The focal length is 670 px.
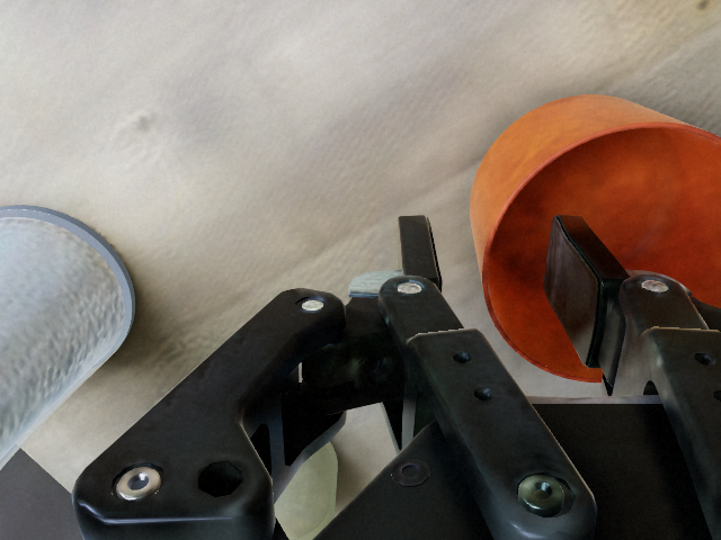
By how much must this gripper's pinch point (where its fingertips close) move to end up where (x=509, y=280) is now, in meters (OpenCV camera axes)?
(0.016, 0.008, 0.043)

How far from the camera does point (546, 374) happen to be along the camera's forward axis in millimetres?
244

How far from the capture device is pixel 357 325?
0.403ft

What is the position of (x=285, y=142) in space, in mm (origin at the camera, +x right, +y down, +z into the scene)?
(-23, -39, 205)

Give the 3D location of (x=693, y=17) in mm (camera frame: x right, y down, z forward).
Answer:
(94, -72, 189)

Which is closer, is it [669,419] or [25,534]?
[669,419]

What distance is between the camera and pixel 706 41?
19.2cm

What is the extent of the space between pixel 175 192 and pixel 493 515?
0.165 m

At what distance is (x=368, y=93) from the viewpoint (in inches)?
7.82

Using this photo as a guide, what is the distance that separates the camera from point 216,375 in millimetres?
100

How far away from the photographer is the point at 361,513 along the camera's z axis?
0.264 ft

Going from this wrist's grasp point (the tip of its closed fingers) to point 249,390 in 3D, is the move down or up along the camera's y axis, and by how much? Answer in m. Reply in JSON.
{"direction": "down", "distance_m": 0.023}

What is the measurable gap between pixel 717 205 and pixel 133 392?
20.4cm

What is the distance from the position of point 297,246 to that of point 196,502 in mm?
148

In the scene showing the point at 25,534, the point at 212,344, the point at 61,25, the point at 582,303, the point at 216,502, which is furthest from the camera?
the point at 25,534

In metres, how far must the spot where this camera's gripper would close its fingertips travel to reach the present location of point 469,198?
0.045

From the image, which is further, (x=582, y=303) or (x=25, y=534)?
(x=25, y=534)

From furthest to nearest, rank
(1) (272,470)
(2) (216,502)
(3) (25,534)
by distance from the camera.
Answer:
(3) (25,534) → (1) (272,470) → (2) (216,502)

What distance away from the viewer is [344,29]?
0.191 m

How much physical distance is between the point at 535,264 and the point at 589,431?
0.132 m

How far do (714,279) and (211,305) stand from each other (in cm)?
15.7

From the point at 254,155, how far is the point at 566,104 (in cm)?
9.3

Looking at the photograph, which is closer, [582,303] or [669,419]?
[669,419]

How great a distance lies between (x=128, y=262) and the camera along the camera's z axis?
8.80 inches

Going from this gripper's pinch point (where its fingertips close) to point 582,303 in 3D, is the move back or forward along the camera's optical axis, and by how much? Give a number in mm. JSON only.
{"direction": "back", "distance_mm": 28}

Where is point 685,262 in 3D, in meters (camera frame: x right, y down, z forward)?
(0.097, -0.002, 0.199)

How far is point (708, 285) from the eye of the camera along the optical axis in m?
0.187
